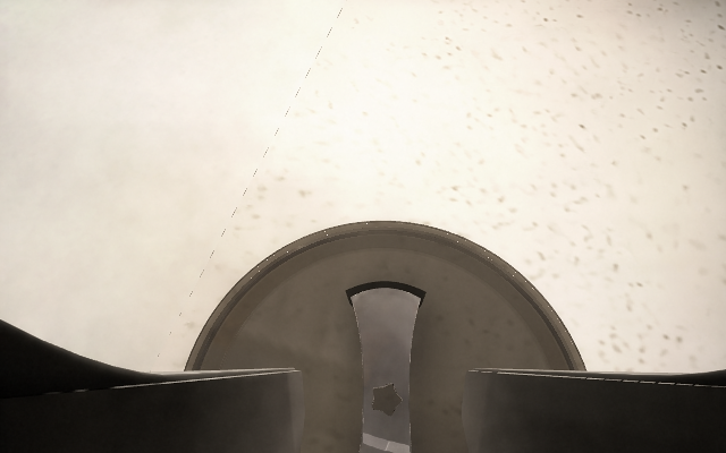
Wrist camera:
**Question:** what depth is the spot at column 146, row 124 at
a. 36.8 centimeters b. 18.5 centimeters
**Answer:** b.

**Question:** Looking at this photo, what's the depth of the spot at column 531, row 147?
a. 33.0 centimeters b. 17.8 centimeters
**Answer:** b.

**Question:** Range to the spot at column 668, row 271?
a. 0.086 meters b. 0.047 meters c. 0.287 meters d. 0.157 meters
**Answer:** d.

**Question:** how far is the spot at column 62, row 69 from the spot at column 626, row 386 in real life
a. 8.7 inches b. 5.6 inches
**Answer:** a.

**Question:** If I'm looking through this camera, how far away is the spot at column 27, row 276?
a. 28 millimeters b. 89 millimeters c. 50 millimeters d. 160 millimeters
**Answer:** d.

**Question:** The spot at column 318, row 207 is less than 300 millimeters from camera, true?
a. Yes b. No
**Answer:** a.

